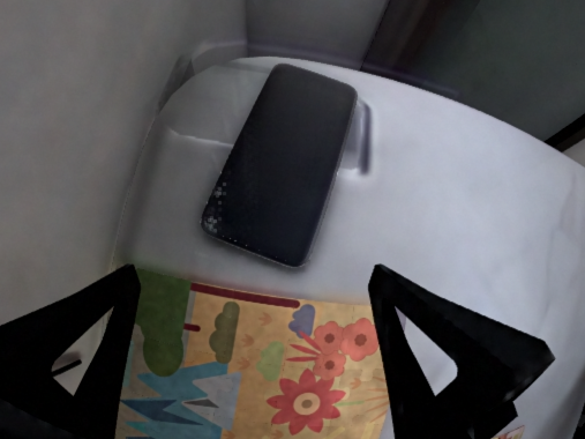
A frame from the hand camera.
Distance from the fingertips to the black phone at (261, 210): 3.6 inches.
Measured from the fingertips, the spot at (211, 165) is 5.2 inches away.
The remaining forward travel before the fingers are even with the spot at (538, 208) is 3.8 inches.
For the fingertips to be even with the spot at (524, 183), the arm must advance 4.7 inches.
In this image, the spot at (524, 183) sits on the gripper's right.
The off-center distance of the spot at (538, 208) from the gripper centerline is 13.6 inches to the right.
